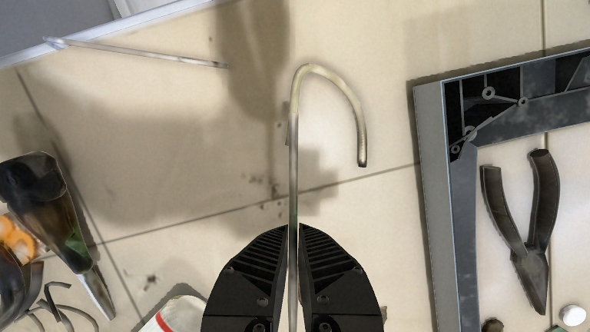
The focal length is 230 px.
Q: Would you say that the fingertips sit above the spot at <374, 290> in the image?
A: Yes.
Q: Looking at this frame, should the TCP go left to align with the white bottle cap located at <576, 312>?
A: No.
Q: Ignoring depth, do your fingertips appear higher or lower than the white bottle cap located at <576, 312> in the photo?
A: In the photo, the fingertips appear higher than the white bottle cap located at <576, 312>.
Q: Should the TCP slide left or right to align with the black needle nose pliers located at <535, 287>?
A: Easy: right.
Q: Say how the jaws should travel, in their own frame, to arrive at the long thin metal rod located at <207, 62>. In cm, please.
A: The gripper should go 6.5 centimeters left, 11.1 centimeters up and 6.9 centimeters forward.
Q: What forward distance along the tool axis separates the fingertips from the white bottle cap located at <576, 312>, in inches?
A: About 2.6 inches along the axis.
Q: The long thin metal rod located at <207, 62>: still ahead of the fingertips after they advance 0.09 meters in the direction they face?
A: No.
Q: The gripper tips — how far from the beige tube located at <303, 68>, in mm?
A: I'd put it at 126 millimeters.
